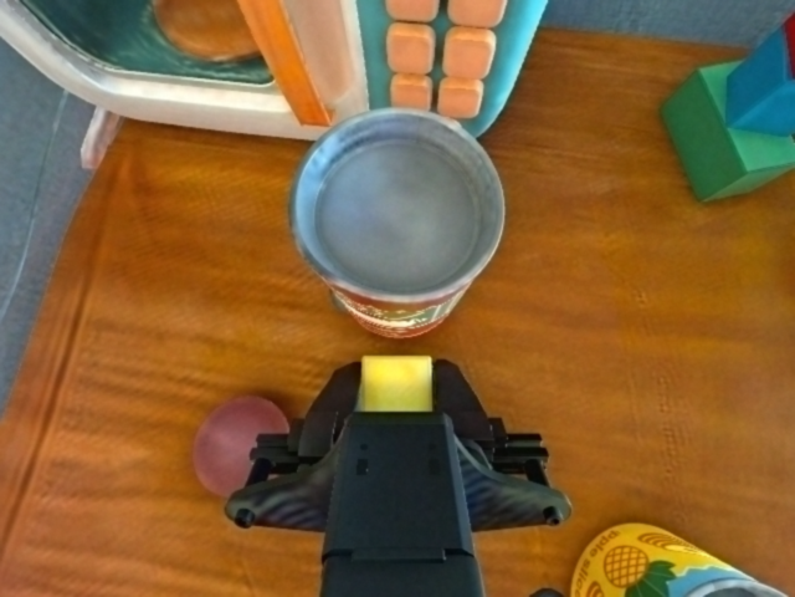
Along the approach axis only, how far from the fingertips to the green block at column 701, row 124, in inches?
Looks like 3.0 in.

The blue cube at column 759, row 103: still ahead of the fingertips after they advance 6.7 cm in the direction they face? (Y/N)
N

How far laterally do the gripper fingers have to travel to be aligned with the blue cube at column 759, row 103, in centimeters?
Roughly 15.9 cm to the right.

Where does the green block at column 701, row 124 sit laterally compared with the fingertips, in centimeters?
Something like 15.6 cm to the right.

